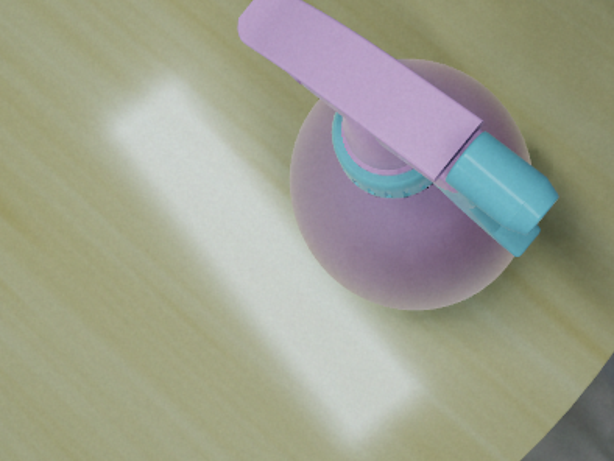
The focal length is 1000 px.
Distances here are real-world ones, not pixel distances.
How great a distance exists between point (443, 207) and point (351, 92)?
0.073 m

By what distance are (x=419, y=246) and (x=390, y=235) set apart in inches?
0.40

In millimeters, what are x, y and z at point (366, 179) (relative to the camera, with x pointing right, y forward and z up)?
(14, 236, 12)

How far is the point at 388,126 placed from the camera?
190 millimetres

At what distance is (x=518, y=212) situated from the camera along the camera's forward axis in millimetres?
178

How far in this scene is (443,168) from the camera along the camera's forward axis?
18.5 centimetres

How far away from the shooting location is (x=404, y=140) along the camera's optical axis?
189 mm

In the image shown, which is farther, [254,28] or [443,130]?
[254,28]

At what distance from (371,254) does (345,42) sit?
0.299ft

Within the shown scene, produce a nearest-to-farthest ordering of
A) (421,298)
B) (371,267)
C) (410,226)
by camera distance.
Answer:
1. (410,226)
2. (371,267)
3. (421,298)

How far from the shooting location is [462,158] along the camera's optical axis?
180 millimetres

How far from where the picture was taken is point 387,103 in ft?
0.628

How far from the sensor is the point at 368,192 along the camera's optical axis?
9.79 inches

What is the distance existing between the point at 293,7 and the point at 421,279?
107 mm

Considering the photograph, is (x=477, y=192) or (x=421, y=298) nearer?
(x=477, y=192)

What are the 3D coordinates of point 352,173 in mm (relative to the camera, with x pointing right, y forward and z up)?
(11, 237, 13)

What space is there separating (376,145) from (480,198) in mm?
38

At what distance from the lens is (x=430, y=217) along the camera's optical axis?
26.0 centimetres

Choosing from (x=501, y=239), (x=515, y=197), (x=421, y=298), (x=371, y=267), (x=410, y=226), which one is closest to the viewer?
(x=515, y=197)

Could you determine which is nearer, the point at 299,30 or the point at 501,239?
the point at 299,30

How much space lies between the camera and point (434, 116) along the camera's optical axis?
188mm

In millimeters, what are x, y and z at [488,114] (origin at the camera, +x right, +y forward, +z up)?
(50, 275, 32)
